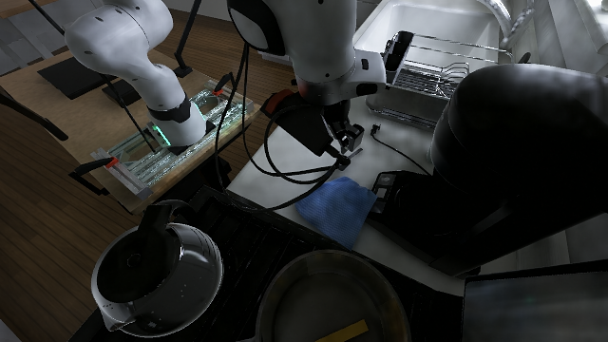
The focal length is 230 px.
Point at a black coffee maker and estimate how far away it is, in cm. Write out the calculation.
Position in the image: (505, 187)
Edge pixels: (456, 87), (531, 244)
Span in the image = sqrt((531 - 456)^2 + (244 - 87)^2) = 174 px
Actual span: about 21.3 cm
Depth = focal length * actual span / span in the image = 230 * 21.3 / 174 = 28.2 cm
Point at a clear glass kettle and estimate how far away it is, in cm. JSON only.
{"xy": [149, 272], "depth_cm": 29.1}
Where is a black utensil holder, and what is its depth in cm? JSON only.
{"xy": [396, 49], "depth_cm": 71.2}
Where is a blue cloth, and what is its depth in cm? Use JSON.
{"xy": [330, 210], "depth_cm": 50.9}
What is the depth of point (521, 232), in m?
0.28
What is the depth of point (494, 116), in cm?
24.1
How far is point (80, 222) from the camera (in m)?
1.52
